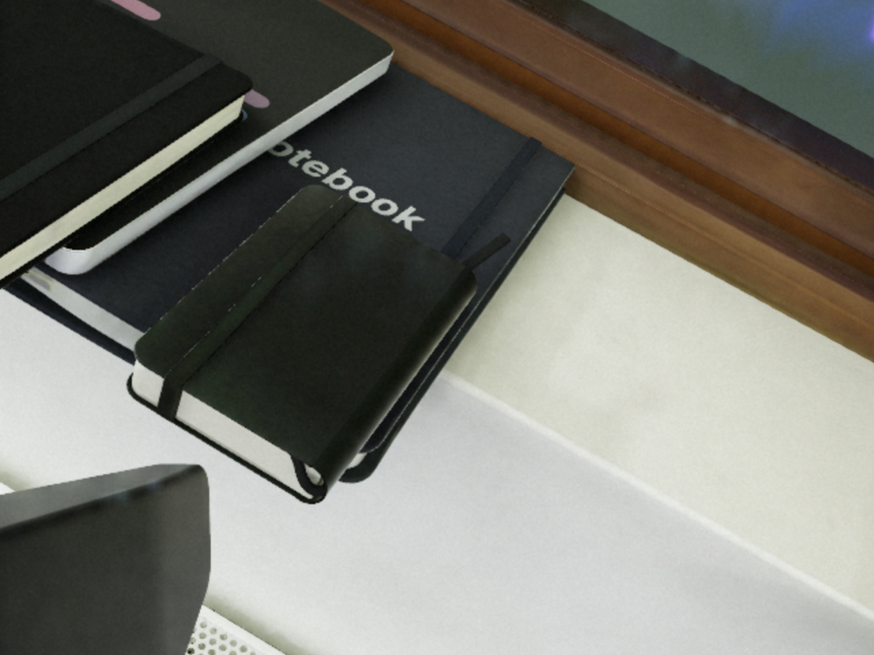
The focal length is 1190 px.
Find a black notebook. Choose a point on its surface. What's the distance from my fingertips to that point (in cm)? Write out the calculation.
Where the fingertips would meet: pixel (635, 532), depth ≈ 10.3 cm
Black notebook: pixel (272, 352), depth ≈ 34.9 cm
Forward = object depth - fingertip depth = 34.9 - 10.3 = 24.6 cm
Right of the fingertips ≈ -8.3 cm
Down from the fingertips ≈ 1.1 cm
Distance = √(forward² + right² + down²) = √(24.6² + (-8.3)² + 1.1²) = 26.0 cm
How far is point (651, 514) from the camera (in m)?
0.415
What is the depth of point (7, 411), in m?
0.520
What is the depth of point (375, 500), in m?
0.463
